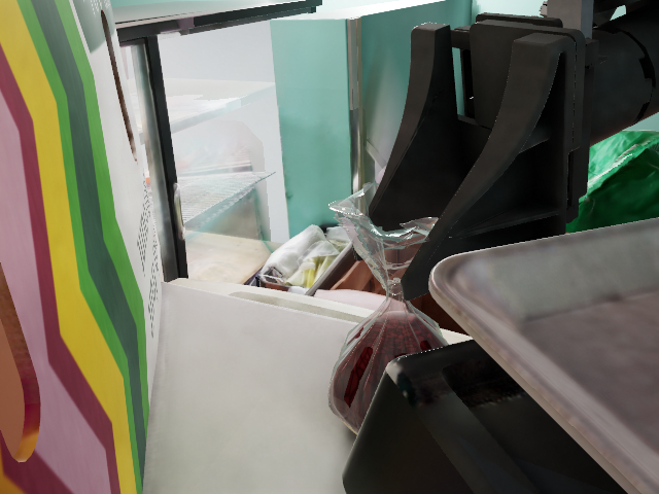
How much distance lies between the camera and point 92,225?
216 millimetres

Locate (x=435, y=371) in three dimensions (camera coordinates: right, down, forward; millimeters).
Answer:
(39, 45, 199)

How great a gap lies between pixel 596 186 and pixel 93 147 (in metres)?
1.010

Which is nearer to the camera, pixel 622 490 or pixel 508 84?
pixel 622 490

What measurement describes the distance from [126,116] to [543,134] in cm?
25.7

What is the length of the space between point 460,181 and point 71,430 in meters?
0.228

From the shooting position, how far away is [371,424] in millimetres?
206

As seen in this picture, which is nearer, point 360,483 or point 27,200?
point 27,200

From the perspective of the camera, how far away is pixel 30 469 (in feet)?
0.438

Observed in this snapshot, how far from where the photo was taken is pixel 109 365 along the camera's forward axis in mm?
220

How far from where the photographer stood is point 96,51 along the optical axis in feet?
0.860

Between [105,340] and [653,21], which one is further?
[653,21]

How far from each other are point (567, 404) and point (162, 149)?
1.320 m

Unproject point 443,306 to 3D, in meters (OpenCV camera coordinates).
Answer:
(0.034, 0.018, 0.165)

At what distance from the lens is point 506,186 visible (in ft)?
0.814

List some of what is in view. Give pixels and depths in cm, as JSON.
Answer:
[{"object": "rolled white plastic bag", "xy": [281, 257], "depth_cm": 156.4}]

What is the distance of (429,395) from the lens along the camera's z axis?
18.8cm

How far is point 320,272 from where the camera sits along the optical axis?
1.587 meters
